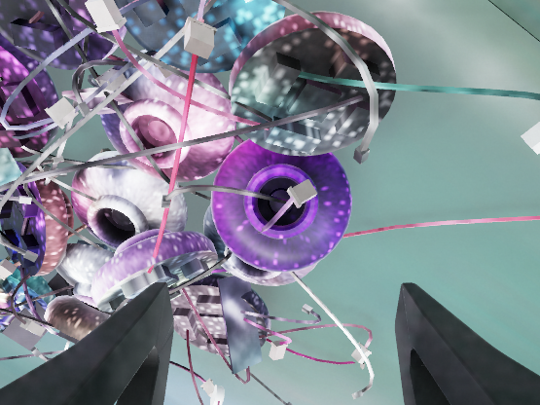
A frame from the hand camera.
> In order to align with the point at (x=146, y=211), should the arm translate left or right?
left
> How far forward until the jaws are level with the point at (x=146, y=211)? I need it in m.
0.056m
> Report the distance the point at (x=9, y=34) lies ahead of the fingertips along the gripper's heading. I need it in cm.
5.6cm
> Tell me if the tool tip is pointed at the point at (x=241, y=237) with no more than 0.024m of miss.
yes
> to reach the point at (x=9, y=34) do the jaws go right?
no
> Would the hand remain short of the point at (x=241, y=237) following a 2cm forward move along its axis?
yes
